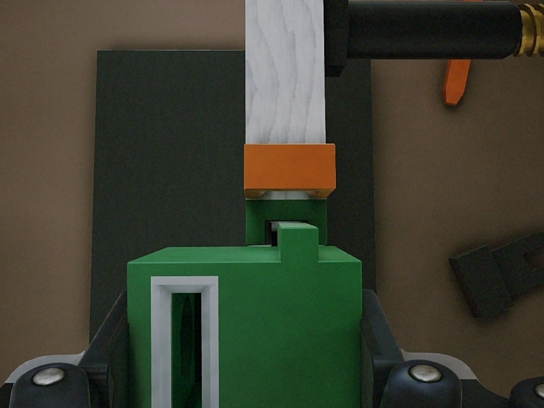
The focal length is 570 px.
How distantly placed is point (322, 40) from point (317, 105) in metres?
0.02

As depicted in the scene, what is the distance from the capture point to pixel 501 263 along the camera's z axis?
0.36 metres

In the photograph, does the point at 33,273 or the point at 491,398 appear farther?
the point at 33,273

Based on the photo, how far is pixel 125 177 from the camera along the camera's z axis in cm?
34.7

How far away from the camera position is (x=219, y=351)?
0.392 ft

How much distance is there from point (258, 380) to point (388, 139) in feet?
0.91

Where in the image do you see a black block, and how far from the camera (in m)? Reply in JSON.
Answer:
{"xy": [496, 272], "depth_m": 0.351}

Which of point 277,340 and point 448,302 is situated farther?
point 448,302

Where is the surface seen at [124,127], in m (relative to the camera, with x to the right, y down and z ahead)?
(-0.090, -0.047, 0.350)

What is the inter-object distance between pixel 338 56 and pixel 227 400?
0.398ft

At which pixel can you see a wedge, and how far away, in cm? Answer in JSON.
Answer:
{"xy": [456, 70], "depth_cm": 36.9}

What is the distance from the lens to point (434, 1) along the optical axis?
0.20m

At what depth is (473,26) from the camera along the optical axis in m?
0.19

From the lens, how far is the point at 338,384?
11.9 centimetres

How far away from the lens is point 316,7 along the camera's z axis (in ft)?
0.58

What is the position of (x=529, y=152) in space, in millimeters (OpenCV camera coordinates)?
(168, -33, 375)

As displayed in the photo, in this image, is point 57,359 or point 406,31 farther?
point 406,31

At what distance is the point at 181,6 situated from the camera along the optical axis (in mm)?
381

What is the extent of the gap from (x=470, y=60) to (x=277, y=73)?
9.86 inches
